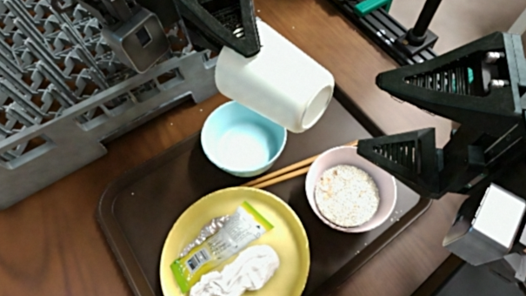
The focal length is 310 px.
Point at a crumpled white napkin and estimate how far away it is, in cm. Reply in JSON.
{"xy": [231, 278], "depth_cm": 37.5}
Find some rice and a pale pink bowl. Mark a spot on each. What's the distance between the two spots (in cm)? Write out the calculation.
Rice: pixel (333, 192), depth ≈ 43.7 cm
Pale pink bowl: pixel (335, 158), depth ≈ 44.9 cm
Difference across the image ≈ 4.8 cm
Depth difference = 44.9 - 43.7 = 1.2 cm
Distance = √(difference across the image² + depth difference²) = √(4.8² + 1.2²) = 4.9 cm
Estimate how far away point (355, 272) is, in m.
0.39
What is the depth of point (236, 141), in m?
0.48
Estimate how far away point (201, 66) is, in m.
0.47
